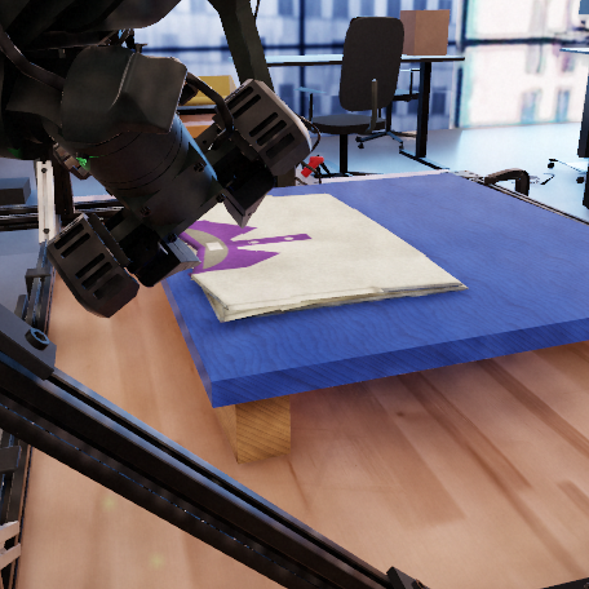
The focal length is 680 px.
Is point [508, 479] out past 20 cm from the camera?
(a) No (b) Yes
=> (b)
Depth to point [34, 429], please.
(a) 10.2 cm (b) 22.3 cm
=> (b)
distance camera point [206, 269]
(a) 97.4 cm (b) 59.7 cm
=> (b)
Give the depth of point [178, 313] relative to the camera.
(a) 27.8 cm (b) 54.9 cm
=> (b)
depth of point [261, 455]
(a) 25.1 cm (b) 49.5 cm (c) 97.6 cm (d) 12.7 cm
=> (b)
